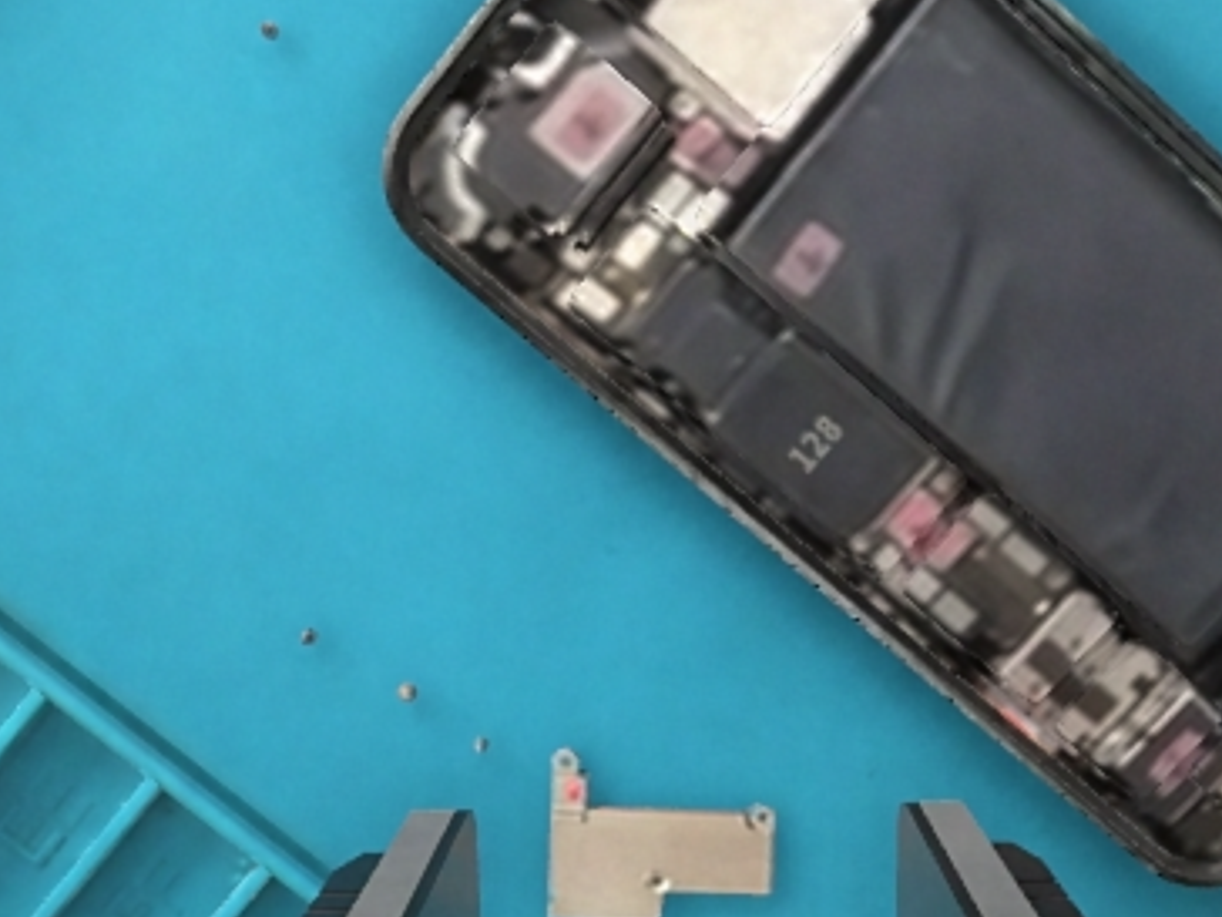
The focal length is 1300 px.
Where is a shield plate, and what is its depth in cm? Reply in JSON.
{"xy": [663, 858], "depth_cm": 18.0}
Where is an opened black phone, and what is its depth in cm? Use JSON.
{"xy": [851, 172], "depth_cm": 16.0}
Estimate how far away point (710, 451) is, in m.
0.17
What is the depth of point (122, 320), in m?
0.17
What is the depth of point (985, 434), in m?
0.17
